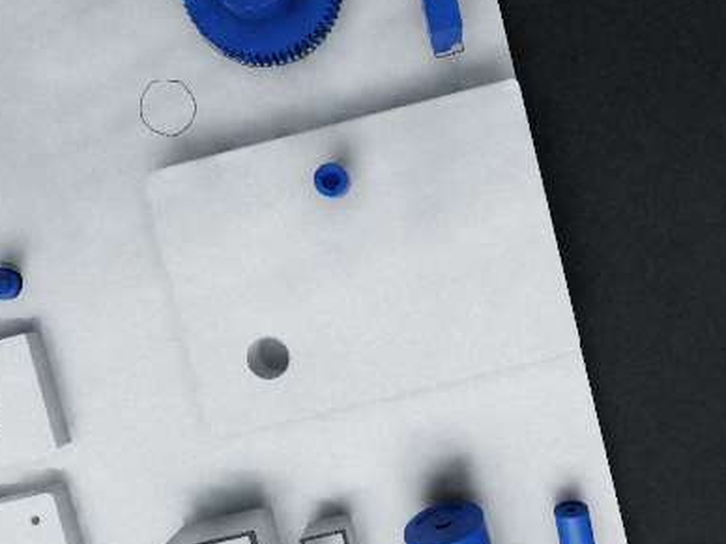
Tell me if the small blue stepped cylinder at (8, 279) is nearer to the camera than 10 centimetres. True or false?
False.
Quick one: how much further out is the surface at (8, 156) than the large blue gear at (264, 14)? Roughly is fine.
Approximately 3 centimetres.
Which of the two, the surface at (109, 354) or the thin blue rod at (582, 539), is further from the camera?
The surface at (109, 354), it's more distant.
